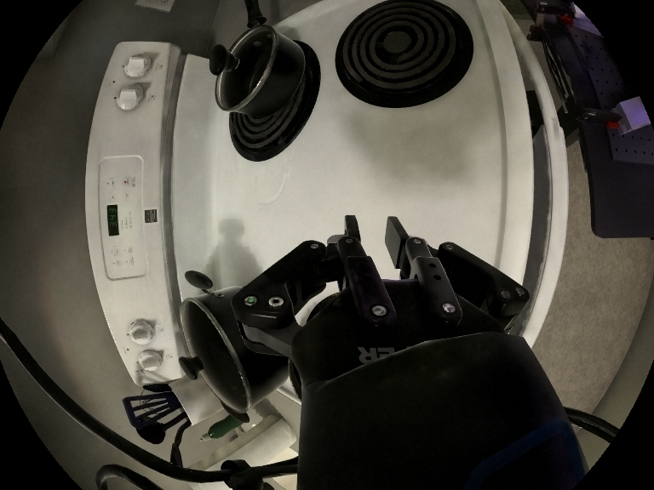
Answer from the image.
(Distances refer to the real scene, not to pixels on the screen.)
Pixel (505, 188) and pixel (100, 128) are 0.619 m apart.
The dark blue slotted spatula near (174, 405) lies at a distance from pixel (357, 257) of about 0.597 m.
The segment joining pixel (565, 157) and the small black saucepan near (267, 95) has a length of 0.404 m.
Of the dark blue slotted spatula near (174, 405) and the oven door near (557, 240), the more distant from the viewpoint is the dark blue slotted spatula.
Between pixel (357, 257) and pixel (364, 116), the one closer to the camera is pixel (357, 257).
